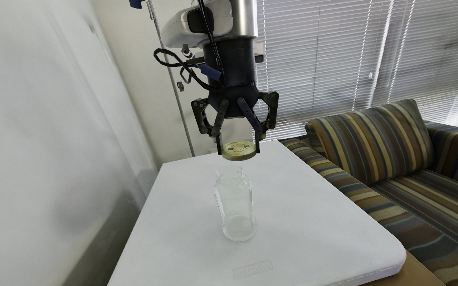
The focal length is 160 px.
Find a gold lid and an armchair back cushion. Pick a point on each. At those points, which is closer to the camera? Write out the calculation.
Gold lid: at (249, 152), depth: about 27.1 cm
Armchair back cushion: at (385, 144), depth: about 75.6 cm
Compare the depths: 27.1 < 75.6
Closer: gold lid
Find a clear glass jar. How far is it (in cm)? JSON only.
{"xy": [229, 189], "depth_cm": 31.2}
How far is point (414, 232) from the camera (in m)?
0.377
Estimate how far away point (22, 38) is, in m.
0.456
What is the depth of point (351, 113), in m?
0.821
